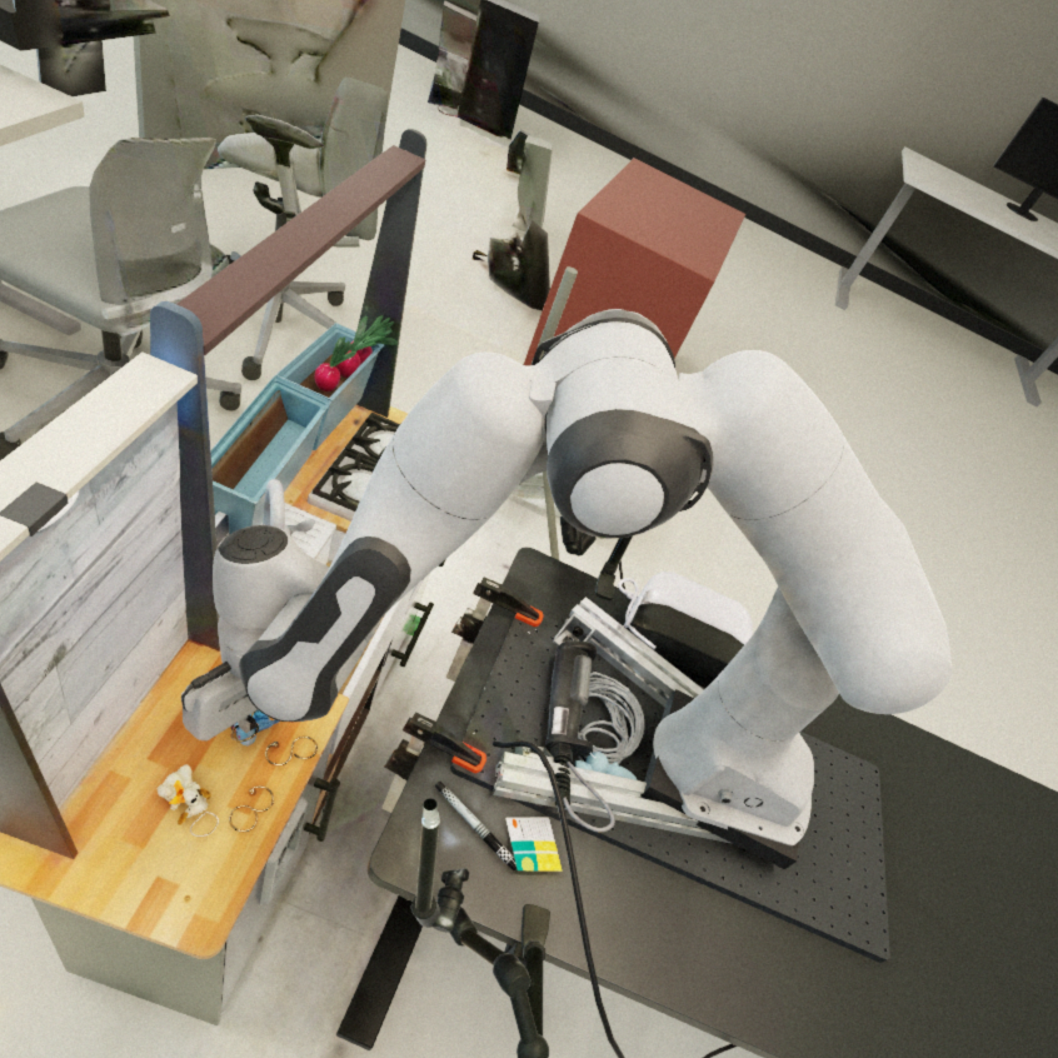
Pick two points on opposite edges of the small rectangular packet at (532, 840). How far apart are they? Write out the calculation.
Physical span ~ 6.6 cm
Edge pixels: (527, 818), (539, 870)
Span in pixels = sqrt((539 - 527)**2 + (870 - 818)**2) = 53 px
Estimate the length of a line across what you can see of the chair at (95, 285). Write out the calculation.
Physical span ~ 52.8 cm
Edge pixels: (29, 200), (141, 345)
Span in pixels = sqrt((141 - 29)**2 + (345 - 200)**2) = 183 px
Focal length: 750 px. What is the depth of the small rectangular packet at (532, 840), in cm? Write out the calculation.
Distance from the camera = focal length * physical span / span in pixels = 750 * 6.6 / 53 = 93.4 cm
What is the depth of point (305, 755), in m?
1.05
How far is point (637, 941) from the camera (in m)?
0.87
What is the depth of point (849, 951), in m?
0.95
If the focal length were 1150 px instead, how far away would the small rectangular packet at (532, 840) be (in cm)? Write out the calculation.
Distance from the camera = focal length * physical span / span in pixels = 1150 * 6.6 / 53 = 143.2 cm
